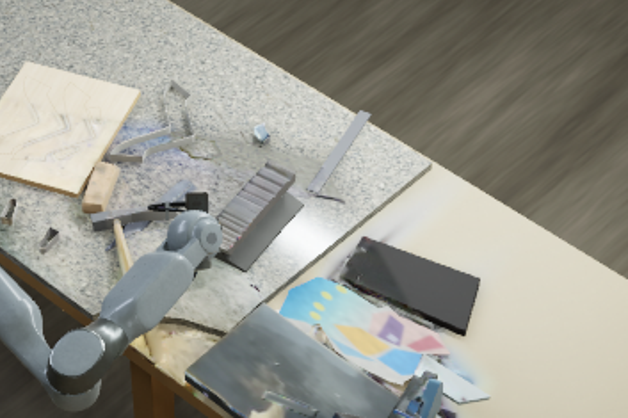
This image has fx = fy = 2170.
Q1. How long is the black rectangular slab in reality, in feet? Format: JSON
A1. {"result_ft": 0.9}

